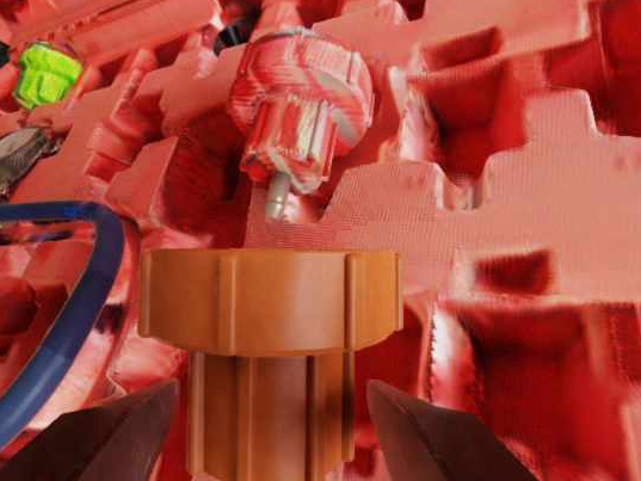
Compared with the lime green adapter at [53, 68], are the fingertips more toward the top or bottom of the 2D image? bottom
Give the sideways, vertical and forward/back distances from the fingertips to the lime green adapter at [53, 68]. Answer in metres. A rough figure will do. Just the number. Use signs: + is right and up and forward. [-0.20, 0.18, 0.25]
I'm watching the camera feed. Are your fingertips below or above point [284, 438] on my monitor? above
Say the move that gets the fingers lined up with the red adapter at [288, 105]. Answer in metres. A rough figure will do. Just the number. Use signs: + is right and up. [0.00, 0.09]
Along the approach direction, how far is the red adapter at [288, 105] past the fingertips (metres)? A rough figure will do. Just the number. 0.06
